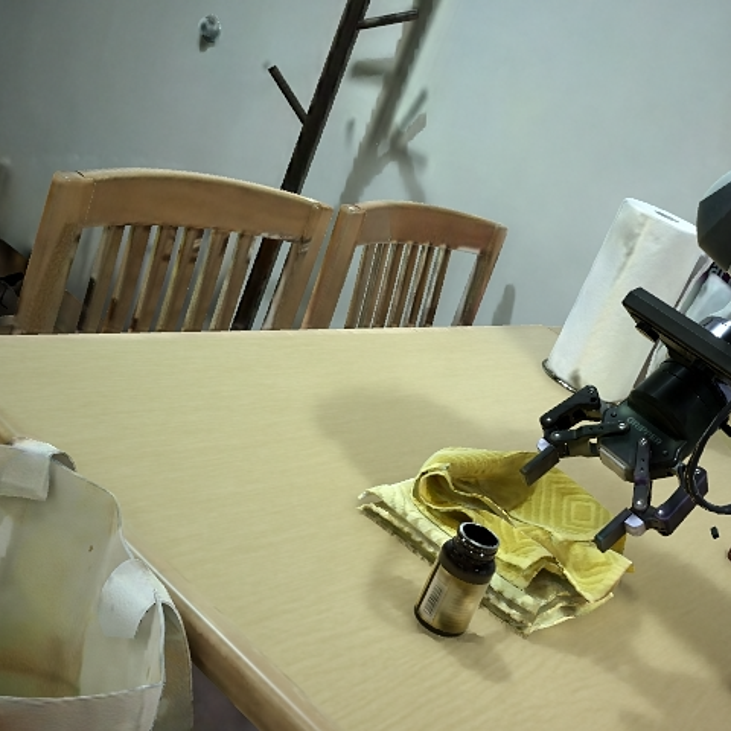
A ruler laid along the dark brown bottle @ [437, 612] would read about 0.093 metres.
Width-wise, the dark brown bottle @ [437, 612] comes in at 0.045 metres.
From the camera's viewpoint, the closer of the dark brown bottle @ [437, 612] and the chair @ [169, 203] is the dark brown bottle.
